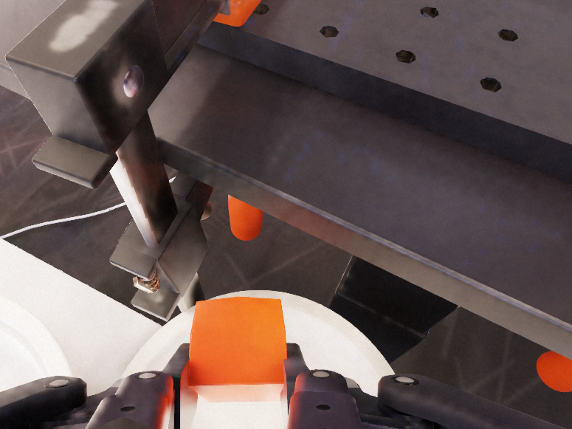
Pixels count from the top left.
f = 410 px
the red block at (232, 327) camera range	12.6 centimetres
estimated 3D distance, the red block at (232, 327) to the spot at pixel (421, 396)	5.8 centimetres
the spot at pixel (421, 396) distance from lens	8.8 centimetres
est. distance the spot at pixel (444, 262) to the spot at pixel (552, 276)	2.6 centimetres
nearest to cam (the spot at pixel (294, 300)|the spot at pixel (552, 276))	The spot at pixel (552, 276)
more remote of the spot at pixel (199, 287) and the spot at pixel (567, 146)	The spot at pixel (199, 287)
